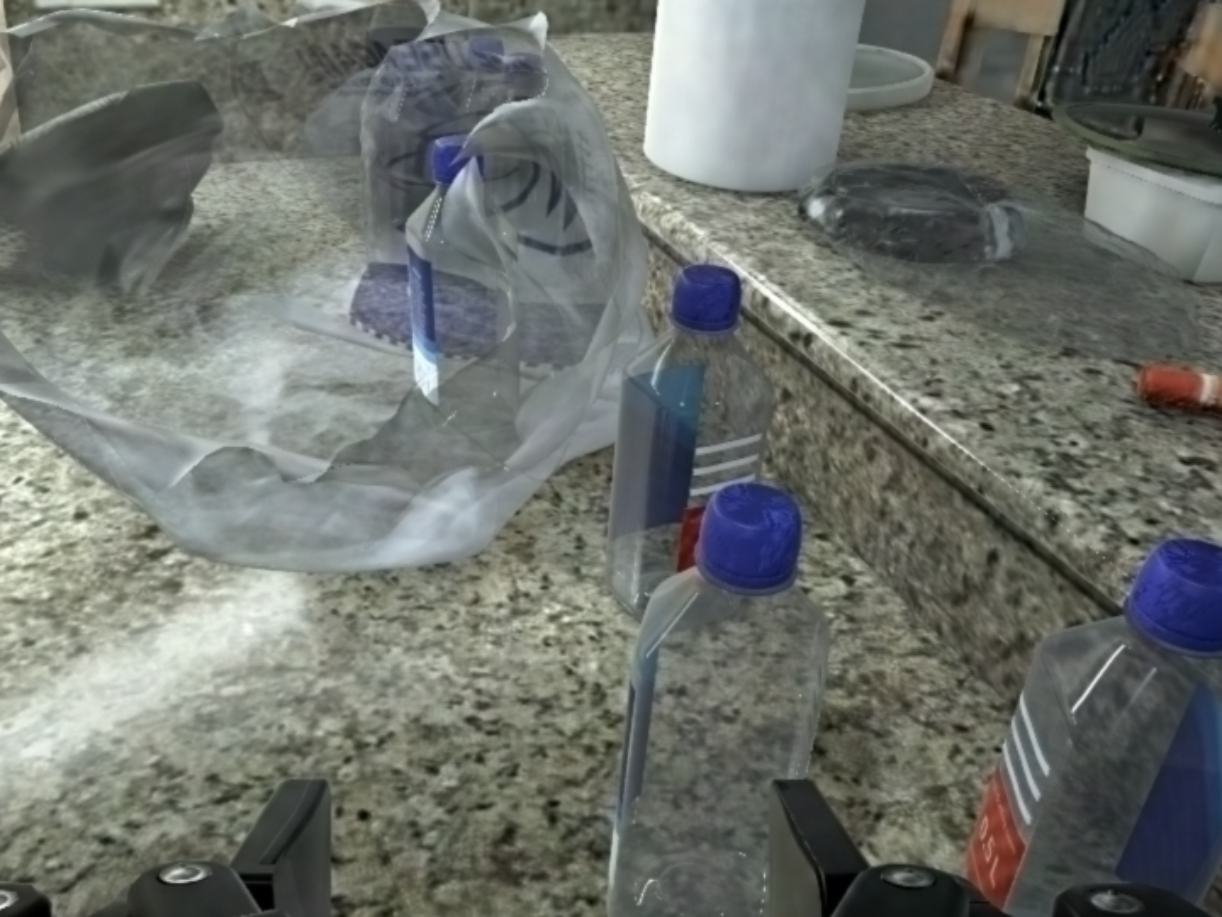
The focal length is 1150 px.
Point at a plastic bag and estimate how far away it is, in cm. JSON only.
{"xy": [207, 320], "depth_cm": 78.0}
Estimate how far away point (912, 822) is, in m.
0.48
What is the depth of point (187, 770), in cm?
48.5
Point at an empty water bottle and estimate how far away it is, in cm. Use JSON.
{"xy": [686, 739], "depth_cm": 36.1}
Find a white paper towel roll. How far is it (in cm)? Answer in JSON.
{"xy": [722, 97], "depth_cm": 80.0}
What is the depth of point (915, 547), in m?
0.59
